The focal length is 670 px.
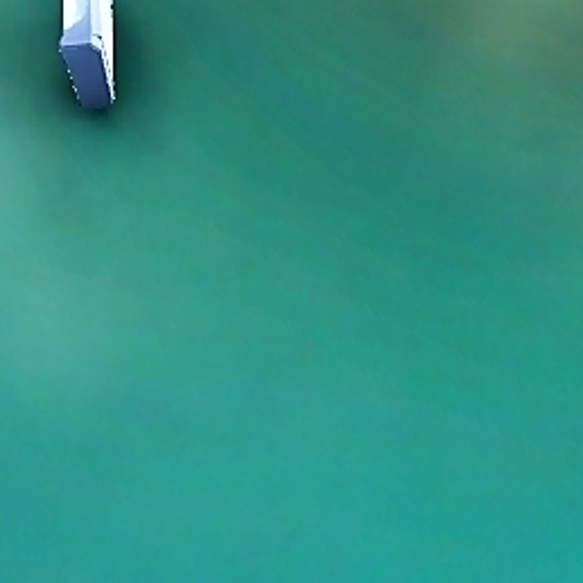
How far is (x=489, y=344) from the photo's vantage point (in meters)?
0.212

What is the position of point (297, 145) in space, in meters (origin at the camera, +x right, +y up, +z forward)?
(0.001, 0.050, 0.232)

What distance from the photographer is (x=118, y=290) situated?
8.23 inches

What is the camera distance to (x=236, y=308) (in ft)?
0.688

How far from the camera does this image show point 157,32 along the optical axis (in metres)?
0.245

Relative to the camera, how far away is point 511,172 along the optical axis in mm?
234

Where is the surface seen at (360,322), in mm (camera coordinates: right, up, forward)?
(21, -10, 211)

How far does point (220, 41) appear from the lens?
24.6cm

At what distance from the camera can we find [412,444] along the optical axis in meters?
0.199

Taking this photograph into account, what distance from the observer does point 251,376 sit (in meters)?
0.202

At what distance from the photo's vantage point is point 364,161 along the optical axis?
23.2 centimetres

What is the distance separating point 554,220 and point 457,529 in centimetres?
10.5

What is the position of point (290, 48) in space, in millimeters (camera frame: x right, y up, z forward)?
(-1, 89, 247)

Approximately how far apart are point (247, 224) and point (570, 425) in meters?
0.116
